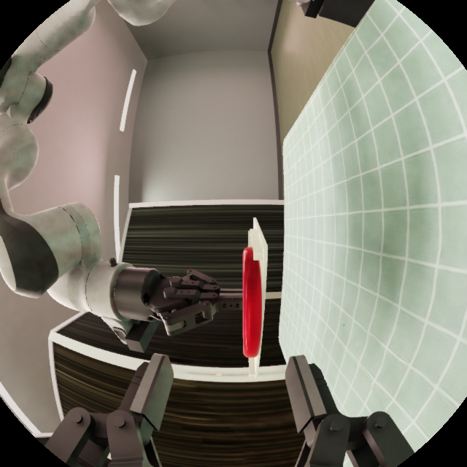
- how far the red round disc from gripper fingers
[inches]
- 1.5 inches
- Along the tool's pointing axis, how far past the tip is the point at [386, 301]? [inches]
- 2.7 inches
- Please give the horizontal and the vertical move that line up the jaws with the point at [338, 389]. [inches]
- 6.5 inches right, 7.7 inches down
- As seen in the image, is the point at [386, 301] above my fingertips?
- yes
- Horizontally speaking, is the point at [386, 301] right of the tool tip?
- yes
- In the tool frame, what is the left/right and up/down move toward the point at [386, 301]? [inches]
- 6.5 inches right, 0.8 inches down
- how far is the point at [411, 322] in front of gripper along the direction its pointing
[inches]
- 0.9 inches
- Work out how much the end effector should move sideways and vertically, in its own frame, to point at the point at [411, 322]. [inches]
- 6.4 inches right, 0.6 inches down
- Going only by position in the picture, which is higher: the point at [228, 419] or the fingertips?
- the fingertips
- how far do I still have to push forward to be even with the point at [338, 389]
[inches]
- 3.0 inches
